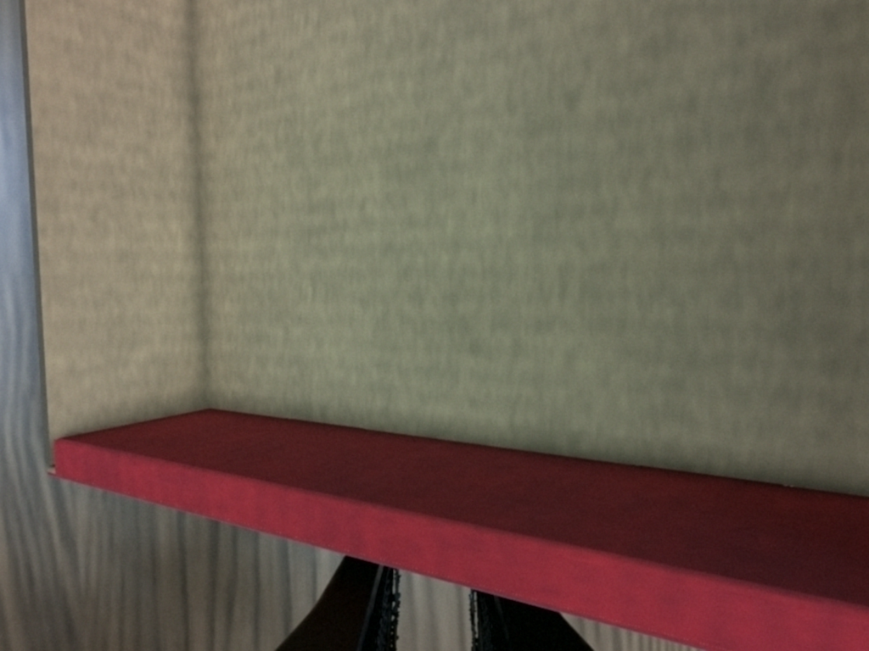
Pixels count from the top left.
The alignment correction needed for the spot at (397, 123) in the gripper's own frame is 0.7 cm left and 6.5 cm up.
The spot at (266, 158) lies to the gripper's left.
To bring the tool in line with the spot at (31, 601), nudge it left.
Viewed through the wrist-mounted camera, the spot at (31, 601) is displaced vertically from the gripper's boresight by 5.8 cm down.
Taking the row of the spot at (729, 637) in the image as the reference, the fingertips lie above it.
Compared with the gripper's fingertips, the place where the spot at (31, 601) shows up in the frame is lower.
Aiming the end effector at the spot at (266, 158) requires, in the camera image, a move up.
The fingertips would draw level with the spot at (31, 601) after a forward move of 2.9 cm.
